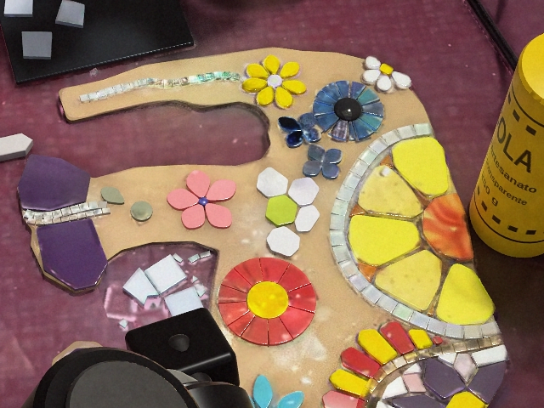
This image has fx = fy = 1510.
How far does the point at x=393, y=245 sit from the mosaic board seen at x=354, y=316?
5.6 cm
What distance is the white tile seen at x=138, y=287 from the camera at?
92.0 cm
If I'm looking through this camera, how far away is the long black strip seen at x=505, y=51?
103.1 cm
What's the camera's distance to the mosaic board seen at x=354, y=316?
92.1 cm
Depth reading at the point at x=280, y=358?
90.3 cm
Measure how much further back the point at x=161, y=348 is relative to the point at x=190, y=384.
12.3 cm
